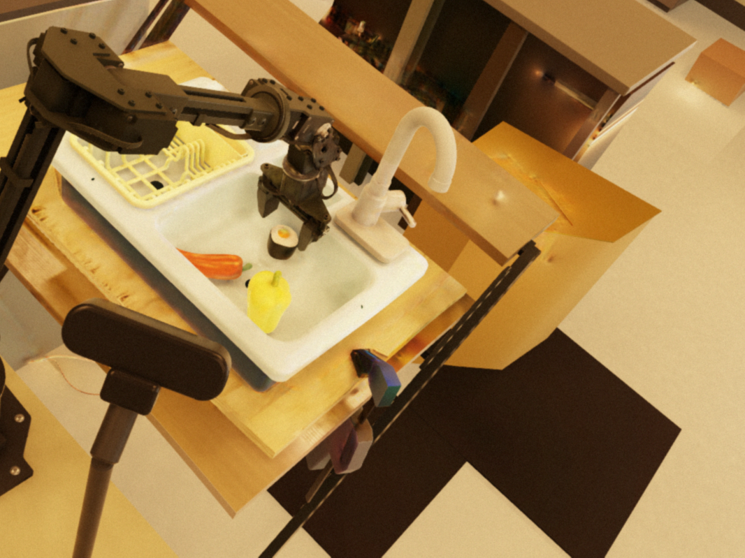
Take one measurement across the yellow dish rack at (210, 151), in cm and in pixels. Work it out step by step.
Actual size ~ 18.7 cm
Edges: (97, 172), (254, 154)
Size in the image = sqrt((254 - 97)**2 + (172 - 154)**2) = 158 px
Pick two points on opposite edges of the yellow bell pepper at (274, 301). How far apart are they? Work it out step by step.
Actual size ~ 4.4 cm
Edges: (247, 301), (290, 301)
Size in the image = 290 - 247 = 43 px
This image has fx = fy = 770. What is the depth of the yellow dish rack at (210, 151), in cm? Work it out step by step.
Depth = focal length * actual size / size in the image = 770 * 18.7 / 158 = 91.1 cm
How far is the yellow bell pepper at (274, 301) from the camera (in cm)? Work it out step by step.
Depth = focal length * actual size / size in the image = 770 * 4.4 / 43 = 78.8 cm
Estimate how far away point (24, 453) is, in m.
0.71
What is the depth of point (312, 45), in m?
1.13
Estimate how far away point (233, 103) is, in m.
0.62
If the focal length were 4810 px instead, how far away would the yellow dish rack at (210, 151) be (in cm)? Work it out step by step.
Depth = focal length * actual size / size in the image = 4810 * 18.7 / 158 = 569.3 cm
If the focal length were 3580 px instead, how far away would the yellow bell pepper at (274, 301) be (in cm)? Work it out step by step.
Depth = focal length * actual size / size in the image = 3580 * 4.4 / 43 = 366.3 cm
